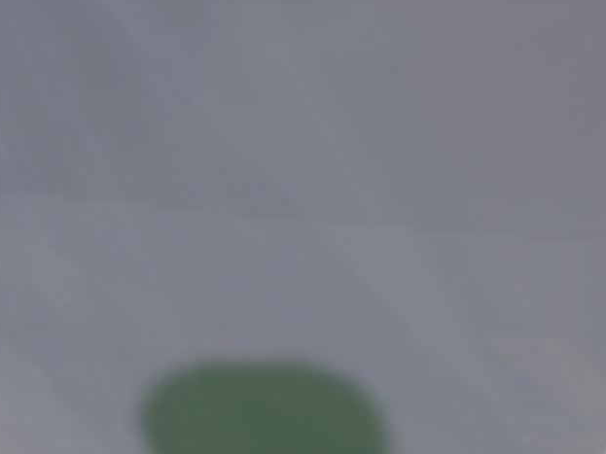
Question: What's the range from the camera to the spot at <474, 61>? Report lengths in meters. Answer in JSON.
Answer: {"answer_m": 0.022}

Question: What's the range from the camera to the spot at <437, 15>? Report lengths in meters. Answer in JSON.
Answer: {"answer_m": 0.021}

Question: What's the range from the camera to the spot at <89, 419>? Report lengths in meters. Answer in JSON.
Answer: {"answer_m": 0.034}

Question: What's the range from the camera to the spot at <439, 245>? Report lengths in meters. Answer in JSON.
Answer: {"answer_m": 0.026}

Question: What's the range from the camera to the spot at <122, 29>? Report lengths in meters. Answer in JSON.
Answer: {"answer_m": 0.022}

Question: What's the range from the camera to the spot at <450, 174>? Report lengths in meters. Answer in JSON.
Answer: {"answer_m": 0.025}

